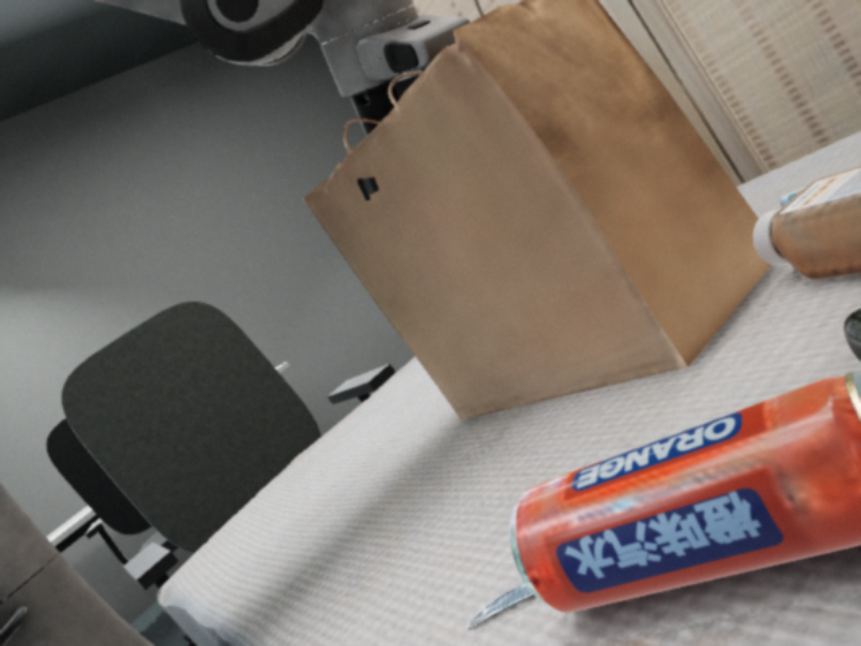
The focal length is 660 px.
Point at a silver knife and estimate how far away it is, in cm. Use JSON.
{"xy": [503, 600], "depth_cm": 34.2}
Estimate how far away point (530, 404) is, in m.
0.59
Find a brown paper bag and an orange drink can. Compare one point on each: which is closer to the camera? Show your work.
Brown paper bag: at (489, 211), depth ≈ 49.9 cm
Orange drink can: at (805, 448), depth ≈ 21.9 cm
Depths: 21.9 < 49.9
Answer: orange drink can
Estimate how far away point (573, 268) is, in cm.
47.1
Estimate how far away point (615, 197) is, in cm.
45.3
